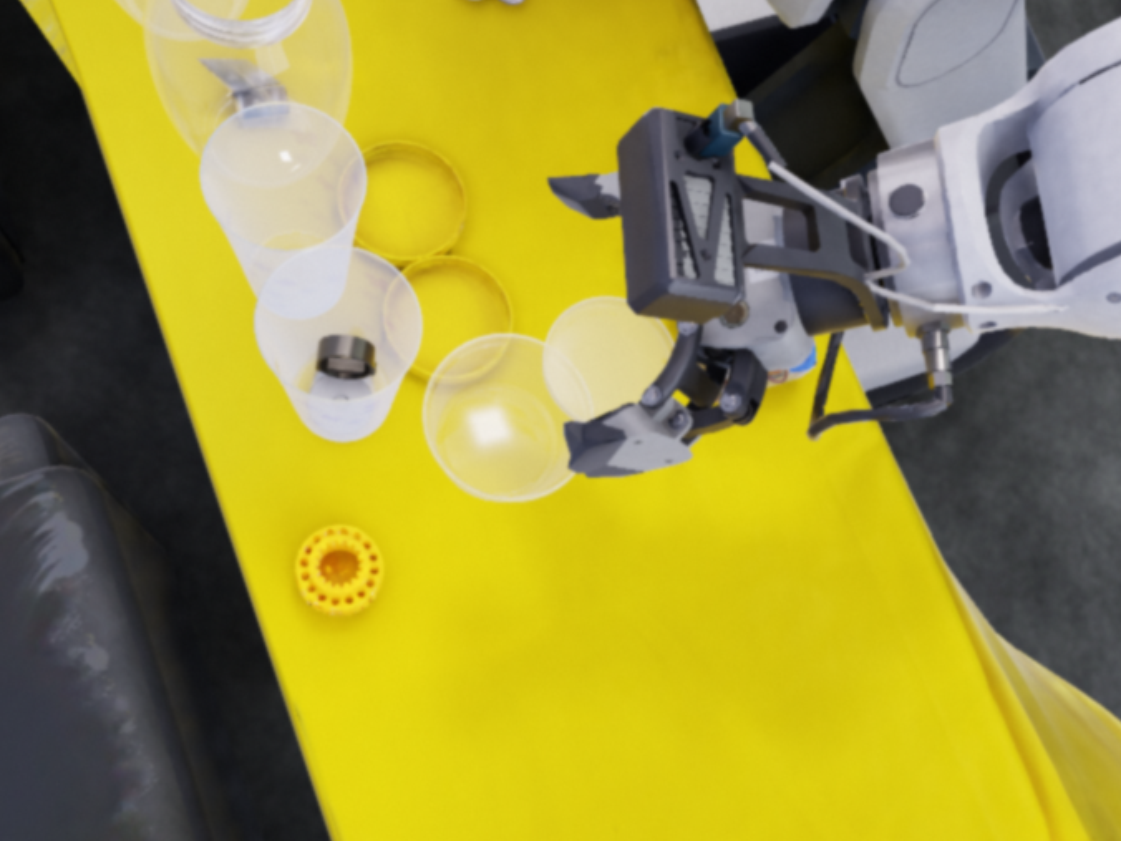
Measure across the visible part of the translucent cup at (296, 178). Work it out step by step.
Actual span ≈ 9.2 cm
Endpoints: (217, 221), (357, 146)
Span in the image = √((357 - 217)² + (221 - 146)²) = 159 px
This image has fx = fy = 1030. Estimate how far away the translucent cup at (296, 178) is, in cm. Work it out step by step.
Distance = focal length · actual span / span in the image = 1030 · 9.2 / 159 = 59.6 cm
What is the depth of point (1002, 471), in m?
1.614
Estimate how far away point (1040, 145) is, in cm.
38.8
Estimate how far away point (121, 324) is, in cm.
142.9
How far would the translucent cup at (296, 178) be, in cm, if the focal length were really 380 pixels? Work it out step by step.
Distance = focal length · actual span / span in the image = 380 · 9.2 / 159 = 22.0 cm
